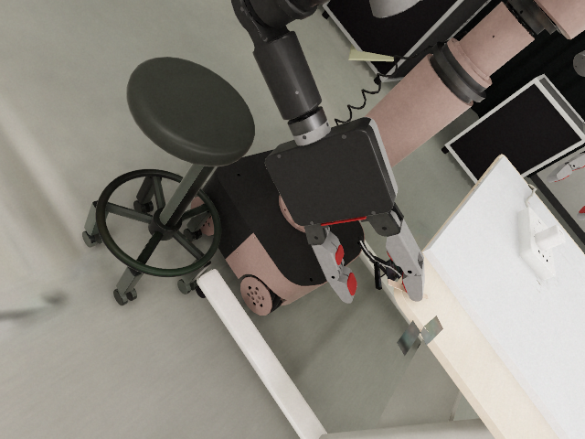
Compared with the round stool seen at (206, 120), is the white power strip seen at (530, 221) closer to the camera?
no

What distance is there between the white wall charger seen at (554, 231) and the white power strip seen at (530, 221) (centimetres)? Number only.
8

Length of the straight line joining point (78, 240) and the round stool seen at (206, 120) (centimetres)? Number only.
58

